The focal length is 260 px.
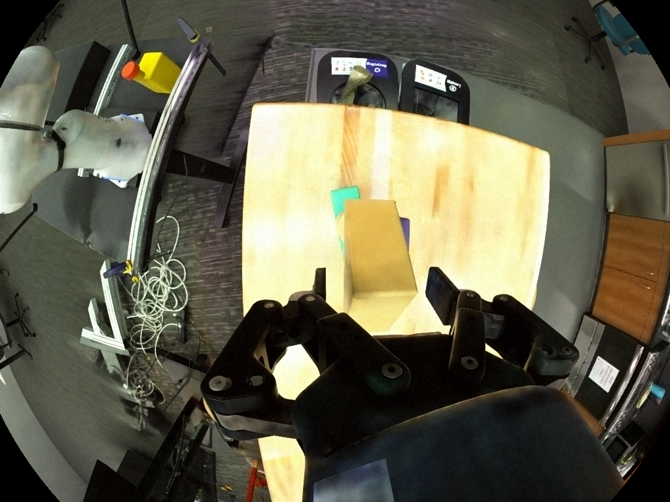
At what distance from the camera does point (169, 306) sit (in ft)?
4.689

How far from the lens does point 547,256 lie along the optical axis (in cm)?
139.6

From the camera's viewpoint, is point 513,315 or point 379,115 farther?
point 379,115

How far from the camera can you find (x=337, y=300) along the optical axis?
1.407 feet

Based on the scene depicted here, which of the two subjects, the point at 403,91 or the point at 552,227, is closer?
the point at 403,91

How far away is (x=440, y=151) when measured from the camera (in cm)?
38.6

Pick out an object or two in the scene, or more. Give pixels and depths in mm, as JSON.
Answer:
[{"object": "triangle block", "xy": [369, 297], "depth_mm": 138}]

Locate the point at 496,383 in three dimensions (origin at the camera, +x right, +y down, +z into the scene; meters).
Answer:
(0.052, 0.042, 0.063)

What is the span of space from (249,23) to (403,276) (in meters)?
1.851

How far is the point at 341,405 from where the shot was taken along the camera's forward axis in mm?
61

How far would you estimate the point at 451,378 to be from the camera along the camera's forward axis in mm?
66

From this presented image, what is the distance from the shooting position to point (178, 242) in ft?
4.449

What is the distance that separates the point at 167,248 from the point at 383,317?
160.6 cm

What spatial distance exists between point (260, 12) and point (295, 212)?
1.695 m

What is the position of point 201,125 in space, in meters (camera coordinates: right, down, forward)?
(-0.779, -0.733, 1.238)

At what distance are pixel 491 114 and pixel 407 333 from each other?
153.4 cm

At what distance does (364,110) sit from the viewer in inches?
14.74

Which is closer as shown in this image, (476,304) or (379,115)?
(476,304)
